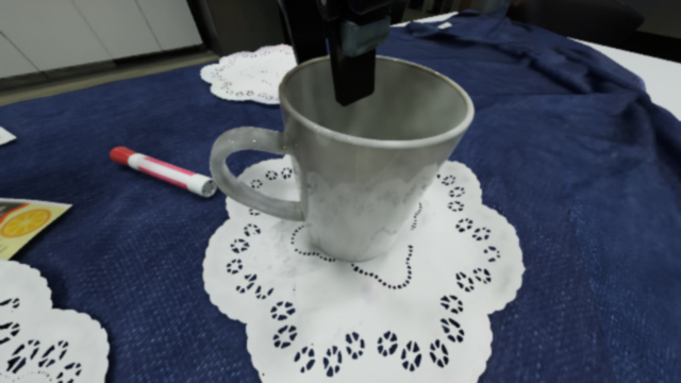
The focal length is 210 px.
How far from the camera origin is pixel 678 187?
25.1 centimetres

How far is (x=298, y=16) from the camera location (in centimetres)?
11.9

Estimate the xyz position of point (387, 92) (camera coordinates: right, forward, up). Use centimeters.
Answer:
(3.2, 13.8, 6.6)

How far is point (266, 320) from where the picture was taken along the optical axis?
139mm

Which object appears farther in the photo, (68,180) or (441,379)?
(68,180)

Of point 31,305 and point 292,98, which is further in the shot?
point 31,305

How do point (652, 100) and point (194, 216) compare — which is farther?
point (652, 100)

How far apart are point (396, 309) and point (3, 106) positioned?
54.3 centimetres

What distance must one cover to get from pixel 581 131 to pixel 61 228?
2.096 ft

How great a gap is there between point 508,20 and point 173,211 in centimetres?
110.7

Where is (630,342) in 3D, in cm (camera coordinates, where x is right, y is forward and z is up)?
(20.3, 14.5, -10.6)

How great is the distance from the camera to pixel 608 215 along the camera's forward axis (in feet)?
0.711

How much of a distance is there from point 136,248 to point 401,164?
213mm

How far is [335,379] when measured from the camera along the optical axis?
123 millimetres

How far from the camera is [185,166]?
229 millimetres

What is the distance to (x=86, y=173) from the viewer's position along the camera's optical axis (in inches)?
8.39

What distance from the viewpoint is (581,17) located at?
35.31 inches
